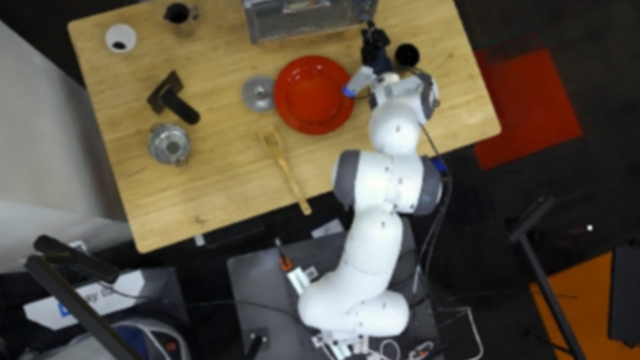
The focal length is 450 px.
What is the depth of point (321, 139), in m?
1.422
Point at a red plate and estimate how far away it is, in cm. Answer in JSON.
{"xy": [318, 101], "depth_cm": 143.1}
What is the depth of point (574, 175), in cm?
232.8
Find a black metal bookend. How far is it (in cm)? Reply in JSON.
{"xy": [171, 81], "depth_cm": 129.0}
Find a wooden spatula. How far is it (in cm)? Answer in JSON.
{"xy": [279, 149], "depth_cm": 139.7}
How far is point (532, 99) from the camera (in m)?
2.356
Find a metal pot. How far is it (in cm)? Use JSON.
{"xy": [178, 144], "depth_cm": 137.9}
